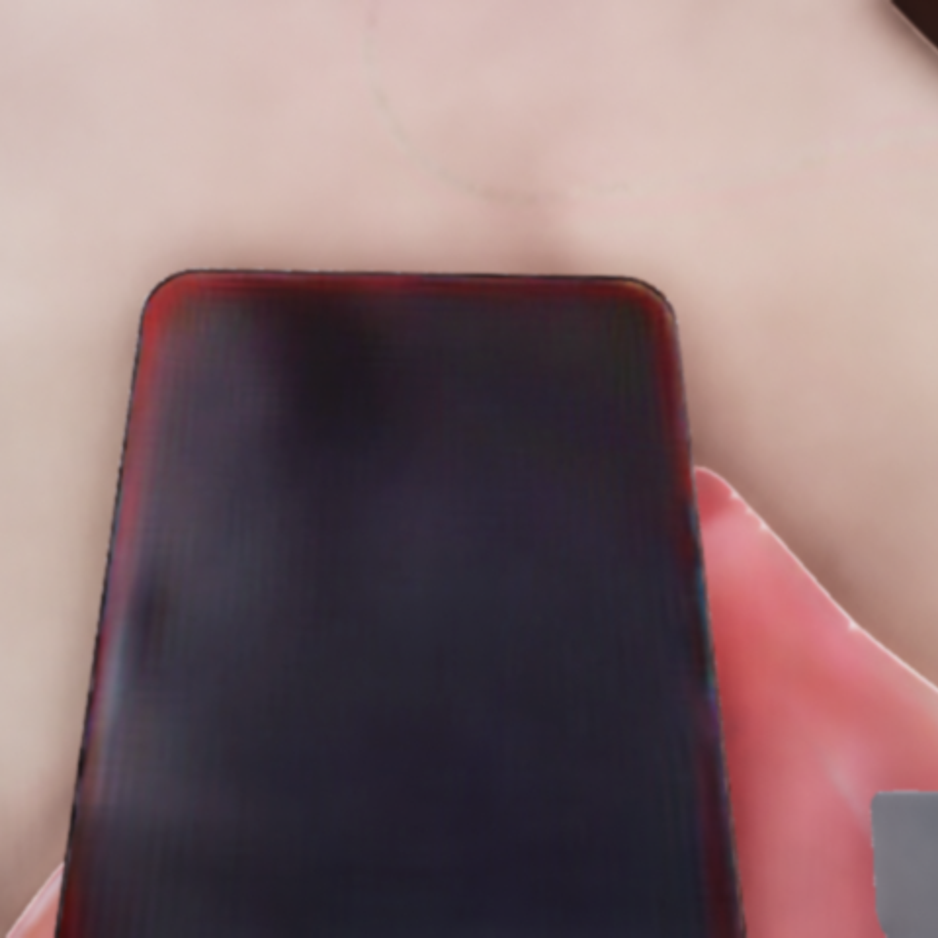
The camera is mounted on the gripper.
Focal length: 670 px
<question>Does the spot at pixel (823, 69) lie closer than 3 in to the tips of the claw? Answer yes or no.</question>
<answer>No.</answer>
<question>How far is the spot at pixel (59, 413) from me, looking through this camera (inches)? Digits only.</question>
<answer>4.0</answer>
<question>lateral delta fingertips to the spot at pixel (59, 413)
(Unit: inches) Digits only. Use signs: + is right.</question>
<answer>-2.1</answer>
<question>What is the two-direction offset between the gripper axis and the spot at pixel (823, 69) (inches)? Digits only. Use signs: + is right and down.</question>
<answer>[3.0, -4.8]</answer>
